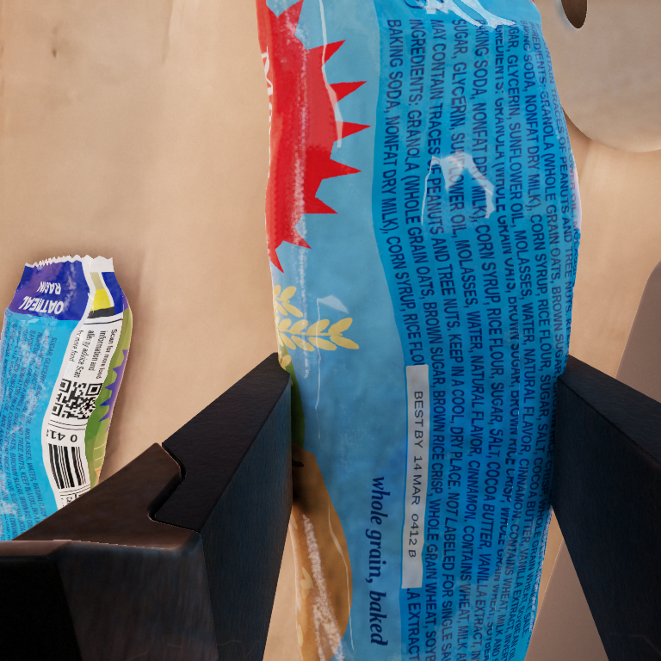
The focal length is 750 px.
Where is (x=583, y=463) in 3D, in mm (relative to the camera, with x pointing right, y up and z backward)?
(30, -16, -90)

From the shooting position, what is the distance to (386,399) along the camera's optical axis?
0.324ft

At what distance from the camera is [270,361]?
0.105 meters

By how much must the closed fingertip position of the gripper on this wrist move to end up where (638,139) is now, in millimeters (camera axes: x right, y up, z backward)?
(72, 60, -90)

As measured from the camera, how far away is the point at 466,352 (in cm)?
9.6

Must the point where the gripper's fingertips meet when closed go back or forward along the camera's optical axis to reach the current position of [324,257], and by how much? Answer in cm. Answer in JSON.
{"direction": "back", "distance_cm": 1.8}

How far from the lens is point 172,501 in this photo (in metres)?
0.068

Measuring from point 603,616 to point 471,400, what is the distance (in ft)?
0.098

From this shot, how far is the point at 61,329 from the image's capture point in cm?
20.4

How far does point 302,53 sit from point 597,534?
2.58 inches

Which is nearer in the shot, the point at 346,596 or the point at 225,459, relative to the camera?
the point at 225,459

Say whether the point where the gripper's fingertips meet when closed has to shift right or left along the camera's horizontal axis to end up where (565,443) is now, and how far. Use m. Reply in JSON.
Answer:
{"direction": "right", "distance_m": 0.017}

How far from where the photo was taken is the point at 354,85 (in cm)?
8.6

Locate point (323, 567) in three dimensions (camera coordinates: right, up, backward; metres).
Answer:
(-0.001, -0.032, -0.101)

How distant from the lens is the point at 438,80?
87 millimetres

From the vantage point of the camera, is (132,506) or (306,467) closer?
(132,506)

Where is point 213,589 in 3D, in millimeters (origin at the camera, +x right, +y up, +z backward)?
(-11, -23, -67)

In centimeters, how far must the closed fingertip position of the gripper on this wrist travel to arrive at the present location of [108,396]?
12.9

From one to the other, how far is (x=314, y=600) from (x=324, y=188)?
5.5 cm

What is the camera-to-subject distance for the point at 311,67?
86 mm

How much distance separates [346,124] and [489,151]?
0.056ft

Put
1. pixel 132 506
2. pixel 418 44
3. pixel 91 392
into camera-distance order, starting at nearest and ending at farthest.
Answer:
pixel 132 506, pixel 418 44, pixel 91 392

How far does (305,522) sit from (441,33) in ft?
0.211

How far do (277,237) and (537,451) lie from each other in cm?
4.4

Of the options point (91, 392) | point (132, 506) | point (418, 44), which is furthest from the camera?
point (91, 392)

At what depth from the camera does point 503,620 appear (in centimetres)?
10.3

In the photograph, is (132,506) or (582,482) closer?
(132,506)
